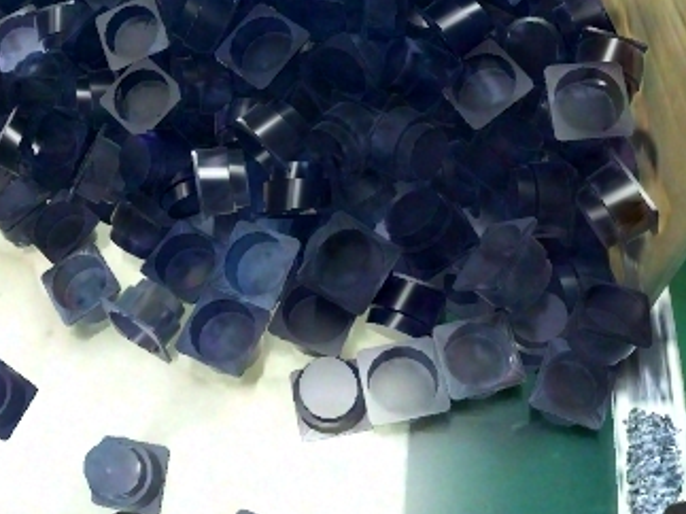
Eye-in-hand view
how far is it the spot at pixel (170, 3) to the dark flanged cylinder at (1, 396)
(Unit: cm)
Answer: 26.8 cm
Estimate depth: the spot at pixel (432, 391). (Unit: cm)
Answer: 33.5 cm
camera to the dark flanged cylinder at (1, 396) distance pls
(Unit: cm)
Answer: 32.8 cm
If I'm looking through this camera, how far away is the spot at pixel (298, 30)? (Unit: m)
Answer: 0.330 m
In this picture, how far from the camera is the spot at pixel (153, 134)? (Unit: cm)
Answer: 36.3 cm
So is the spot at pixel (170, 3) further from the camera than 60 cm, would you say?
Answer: no
